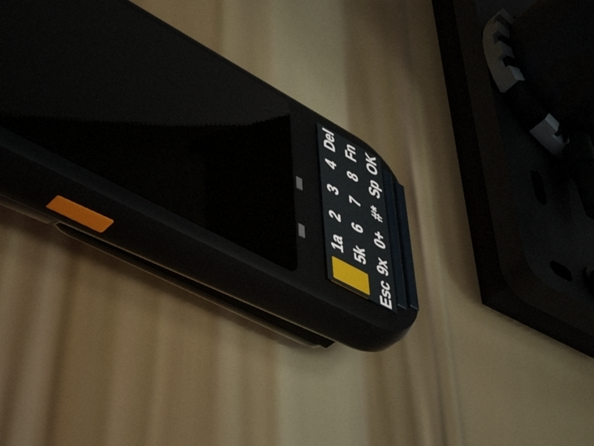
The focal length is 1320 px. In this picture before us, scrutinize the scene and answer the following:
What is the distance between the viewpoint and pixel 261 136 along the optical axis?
0.354 metres

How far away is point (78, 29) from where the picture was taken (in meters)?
0.325

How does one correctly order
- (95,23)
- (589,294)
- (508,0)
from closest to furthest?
(95,23), (589,294), (508,0)

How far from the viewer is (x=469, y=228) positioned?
0.454m

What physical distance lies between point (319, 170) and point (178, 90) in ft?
0.158

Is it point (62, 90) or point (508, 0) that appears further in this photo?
point (508, 0)

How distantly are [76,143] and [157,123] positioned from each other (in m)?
0.030

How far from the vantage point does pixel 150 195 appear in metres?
0.310

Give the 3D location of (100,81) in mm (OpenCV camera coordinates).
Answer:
(-48, -34, 320)

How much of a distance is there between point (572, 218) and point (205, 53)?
6.12 inches

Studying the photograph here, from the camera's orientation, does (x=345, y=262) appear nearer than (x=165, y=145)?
No

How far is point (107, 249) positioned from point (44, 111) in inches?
1.54

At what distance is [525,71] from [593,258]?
70mm

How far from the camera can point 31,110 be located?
298mm

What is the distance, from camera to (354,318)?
0.341 m

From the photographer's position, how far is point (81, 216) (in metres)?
0.303

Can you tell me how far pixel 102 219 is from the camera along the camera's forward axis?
0.998 ft

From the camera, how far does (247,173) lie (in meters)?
0.340

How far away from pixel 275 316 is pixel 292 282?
0.69 inches

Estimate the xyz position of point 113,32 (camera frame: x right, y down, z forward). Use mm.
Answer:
(-46, -48, 334)

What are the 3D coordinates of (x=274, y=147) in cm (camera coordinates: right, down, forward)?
(-0.6, -2.0, 35.5)

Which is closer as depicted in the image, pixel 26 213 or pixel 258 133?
pixel 26 213

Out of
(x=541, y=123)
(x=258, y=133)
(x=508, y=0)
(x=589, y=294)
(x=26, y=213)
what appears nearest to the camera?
(x=26, y=213)
